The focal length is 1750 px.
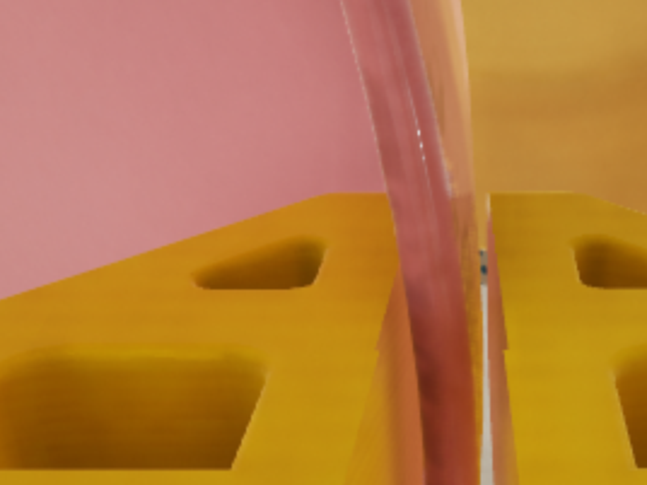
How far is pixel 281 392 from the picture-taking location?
67 millimetres

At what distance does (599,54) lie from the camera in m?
0.285

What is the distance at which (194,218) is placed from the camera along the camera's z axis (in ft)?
0.436

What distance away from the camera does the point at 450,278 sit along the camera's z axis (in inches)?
2.89

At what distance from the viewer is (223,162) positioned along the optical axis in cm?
12.5

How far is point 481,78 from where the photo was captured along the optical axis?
0.993ft

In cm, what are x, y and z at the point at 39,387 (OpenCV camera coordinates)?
(-1.1, 0.6, 7.2)

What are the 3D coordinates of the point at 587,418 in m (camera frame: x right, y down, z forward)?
(0.010, 0.006, 0.063)

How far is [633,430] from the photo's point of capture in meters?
0.072

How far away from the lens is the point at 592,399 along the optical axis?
65 millimetres

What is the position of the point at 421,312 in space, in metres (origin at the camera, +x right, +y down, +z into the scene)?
(0.004, 0.003, 0.074)

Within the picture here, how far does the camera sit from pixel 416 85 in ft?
0.224

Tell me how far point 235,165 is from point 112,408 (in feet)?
0.172
